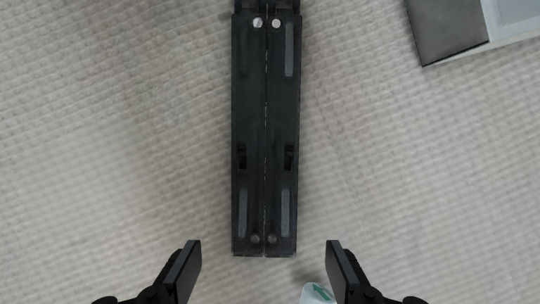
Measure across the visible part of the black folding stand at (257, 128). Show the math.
Physical size ~ 6.0 cm
Endpoints: (231, 128), (299, 128)
Size in the image = 299 - 231 = 68 px
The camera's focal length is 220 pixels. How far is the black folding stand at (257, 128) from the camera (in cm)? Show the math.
Distance from the camera = focal length * physical size / size in the image = 220 * 6.0 / 68 = 19.4 cm
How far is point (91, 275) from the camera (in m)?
0.223
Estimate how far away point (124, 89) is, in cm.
20.9
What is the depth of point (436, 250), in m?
0.224
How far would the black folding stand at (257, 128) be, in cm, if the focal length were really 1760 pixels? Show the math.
Distance from the camera = focal length * physical size / size in the image = 1760 * 6.0 / 68 = 155.3 cm
